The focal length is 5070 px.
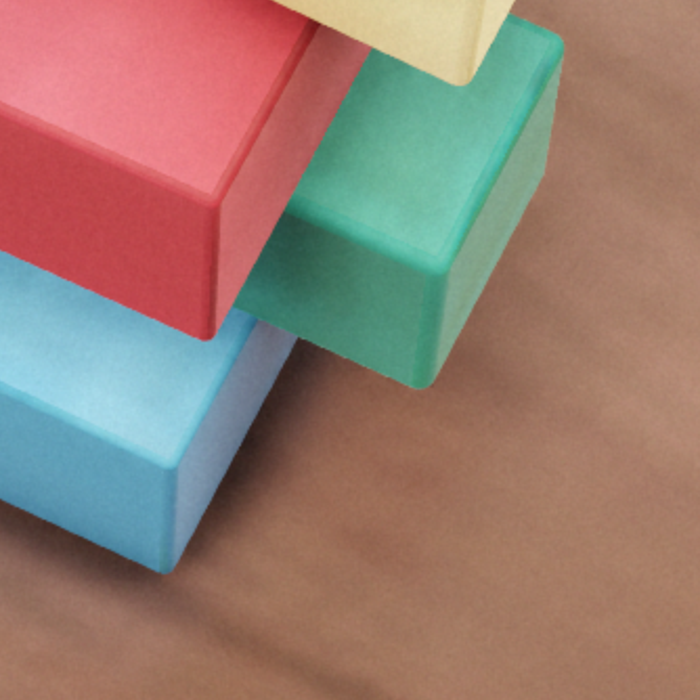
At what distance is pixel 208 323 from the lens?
0.472 meters

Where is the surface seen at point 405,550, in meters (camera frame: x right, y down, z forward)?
(0.006, 0.021, 0.531)

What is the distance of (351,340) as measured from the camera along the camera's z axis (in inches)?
19.78

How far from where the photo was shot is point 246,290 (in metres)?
0.503

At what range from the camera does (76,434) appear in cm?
50.6

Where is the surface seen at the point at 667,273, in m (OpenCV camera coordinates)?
(0.034, -0.008, 0.546)

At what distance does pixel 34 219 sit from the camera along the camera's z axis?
1.539 ft

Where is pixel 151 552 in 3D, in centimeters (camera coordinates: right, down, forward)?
(-2.0, 2.1, 52.3)

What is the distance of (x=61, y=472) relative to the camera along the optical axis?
0.516 metres

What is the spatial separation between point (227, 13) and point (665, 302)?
10.1cm

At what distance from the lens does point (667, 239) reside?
0.547 m

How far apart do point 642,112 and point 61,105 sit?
0.116m

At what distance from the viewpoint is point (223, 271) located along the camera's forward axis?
1.528 ft

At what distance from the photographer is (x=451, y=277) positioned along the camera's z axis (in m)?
0.485
